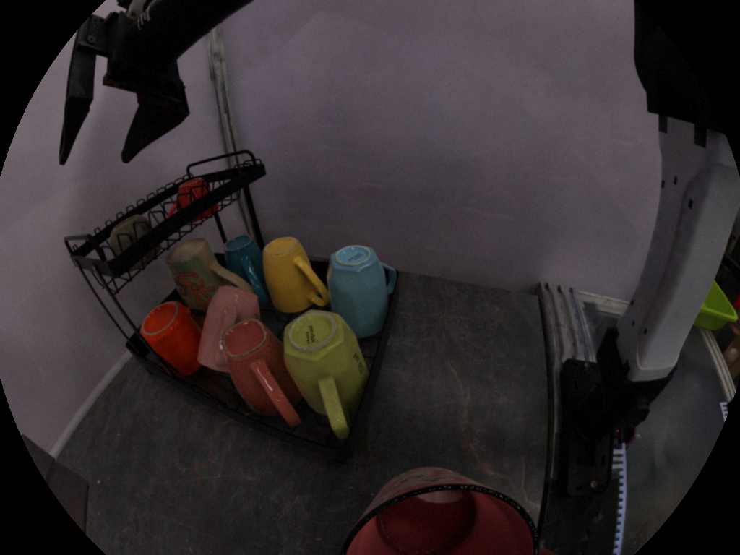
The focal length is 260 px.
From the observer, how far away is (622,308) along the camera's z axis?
37.6 centimetres

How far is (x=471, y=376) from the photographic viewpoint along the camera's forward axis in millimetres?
328

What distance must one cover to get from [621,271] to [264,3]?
92.5 centimetres

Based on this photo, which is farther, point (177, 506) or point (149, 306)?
point (149, 306)

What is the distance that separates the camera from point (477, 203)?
44.0cm

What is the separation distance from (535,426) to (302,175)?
2.030 ft

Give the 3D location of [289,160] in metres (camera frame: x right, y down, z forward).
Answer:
(-0.178, -0.258, 0.526)

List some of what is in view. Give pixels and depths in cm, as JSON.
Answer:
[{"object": "salmon pink cup", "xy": [249, 355], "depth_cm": 22.6}, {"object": "yellow green cup", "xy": [327, 387], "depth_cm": 22.1}, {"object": "black dish rack", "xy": [176, 223], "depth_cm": 21.3}]

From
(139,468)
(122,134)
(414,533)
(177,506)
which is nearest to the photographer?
(414,533)

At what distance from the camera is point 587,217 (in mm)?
359

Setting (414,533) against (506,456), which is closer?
(414,533)

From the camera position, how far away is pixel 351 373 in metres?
0.24

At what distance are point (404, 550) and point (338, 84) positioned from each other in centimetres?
62.8

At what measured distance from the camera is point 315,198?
1.850ft

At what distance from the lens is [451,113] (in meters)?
0.36

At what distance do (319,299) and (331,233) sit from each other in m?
0.24

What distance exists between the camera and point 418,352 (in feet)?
1.22

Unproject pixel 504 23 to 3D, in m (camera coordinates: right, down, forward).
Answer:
(0.204, -0.386, 0.229)
